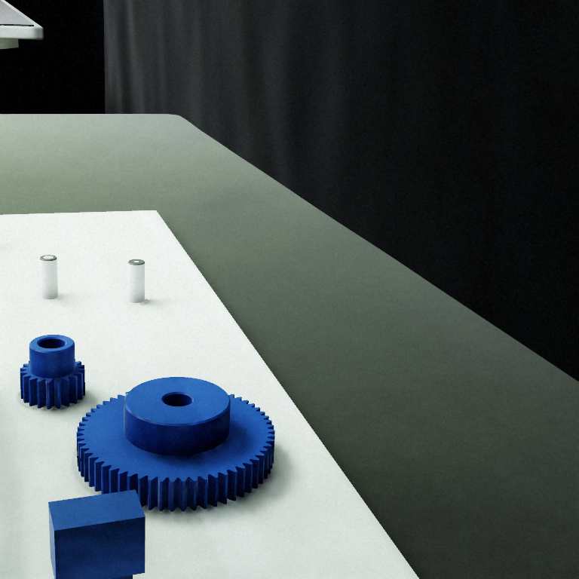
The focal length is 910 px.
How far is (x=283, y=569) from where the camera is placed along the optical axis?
0.242 metres

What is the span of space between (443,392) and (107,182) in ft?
1.211

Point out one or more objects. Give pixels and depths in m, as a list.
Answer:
- large blue gear (150, 456): 0.273 m
- blue block (113, 531): 0.214 m

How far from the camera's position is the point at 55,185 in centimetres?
63.9

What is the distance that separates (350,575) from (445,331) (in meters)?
0.200

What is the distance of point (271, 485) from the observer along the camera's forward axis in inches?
11.05

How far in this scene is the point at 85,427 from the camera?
0.287 metres

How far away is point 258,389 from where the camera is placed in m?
0.342

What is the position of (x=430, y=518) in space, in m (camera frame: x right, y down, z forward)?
(0.043, 0.070, 0.280)

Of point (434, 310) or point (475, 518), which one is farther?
point (434, 310)

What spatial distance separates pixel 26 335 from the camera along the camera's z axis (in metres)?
0.376

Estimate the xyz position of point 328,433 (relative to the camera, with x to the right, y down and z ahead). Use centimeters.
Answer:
(1.4, 5.1, 32.7)

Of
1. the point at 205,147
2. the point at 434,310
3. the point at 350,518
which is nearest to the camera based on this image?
the point at 350,518

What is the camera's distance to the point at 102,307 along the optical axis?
41.1 centimetres

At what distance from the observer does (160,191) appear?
2.100ft

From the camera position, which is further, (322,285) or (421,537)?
(322,285)

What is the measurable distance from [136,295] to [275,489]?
0.164 meters

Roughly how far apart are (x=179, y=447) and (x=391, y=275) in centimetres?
24.6
